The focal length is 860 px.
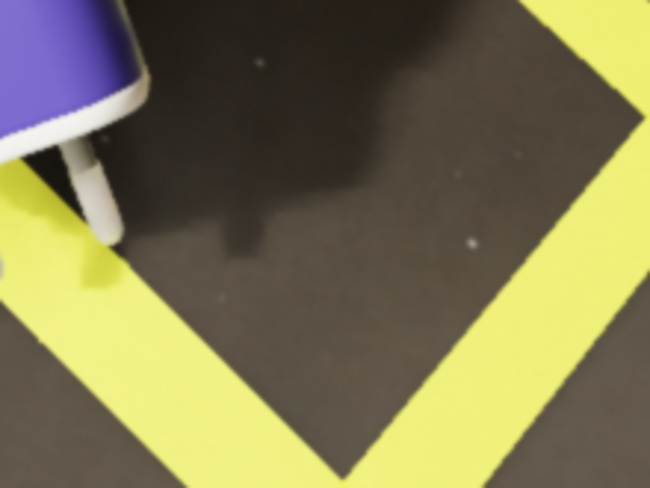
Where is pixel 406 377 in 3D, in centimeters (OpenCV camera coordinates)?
(1.3, 2.3, 15.2)

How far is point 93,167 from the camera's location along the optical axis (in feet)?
0.373

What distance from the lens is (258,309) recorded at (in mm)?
146

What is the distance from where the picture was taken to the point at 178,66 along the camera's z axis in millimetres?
156

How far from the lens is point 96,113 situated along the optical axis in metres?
0.099

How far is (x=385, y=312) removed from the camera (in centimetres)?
15.4

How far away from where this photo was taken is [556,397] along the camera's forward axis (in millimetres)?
160

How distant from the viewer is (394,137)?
16.6 centimetres

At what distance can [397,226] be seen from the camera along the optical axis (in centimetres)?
16.0

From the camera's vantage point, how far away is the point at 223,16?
6.38 inches
